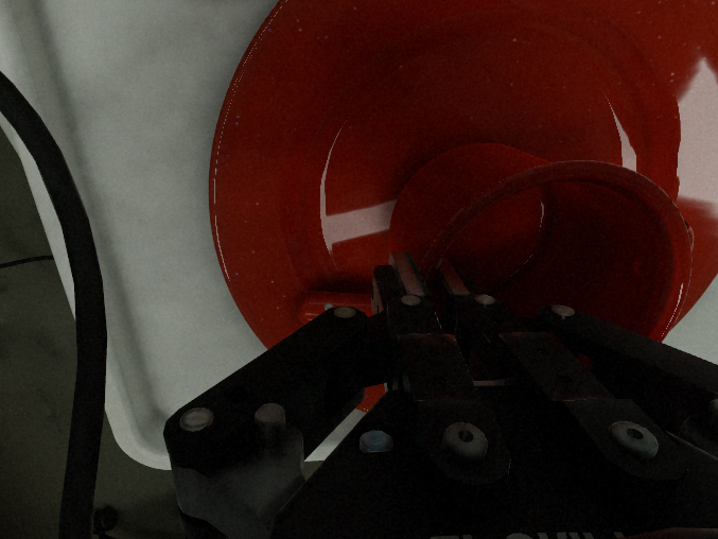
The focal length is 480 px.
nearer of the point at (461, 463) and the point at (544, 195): point at (461, 463)
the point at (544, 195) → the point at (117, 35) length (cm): 20.6
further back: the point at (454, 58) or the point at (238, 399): point at (454, 58)
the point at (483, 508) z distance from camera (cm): 6.9
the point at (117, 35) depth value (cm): 20.7
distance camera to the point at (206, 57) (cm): 21.4
